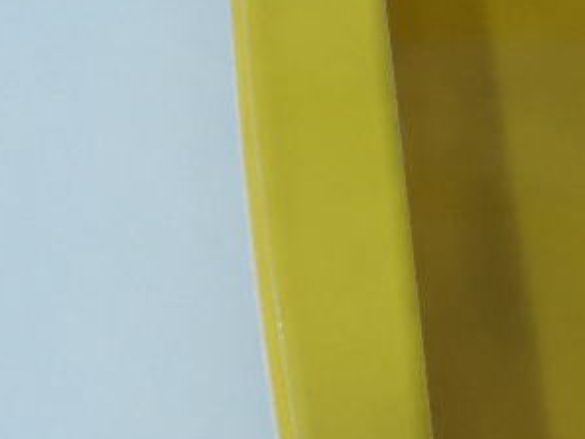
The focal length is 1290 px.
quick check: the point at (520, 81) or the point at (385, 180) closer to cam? The point at (385, 180).
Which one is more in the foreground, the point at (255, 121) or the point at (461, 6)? The point at (255, 121).
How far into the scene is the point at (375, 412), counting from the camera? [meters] About 0.114 metres.
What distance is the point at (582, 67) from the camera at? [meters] About 0.213 metres.
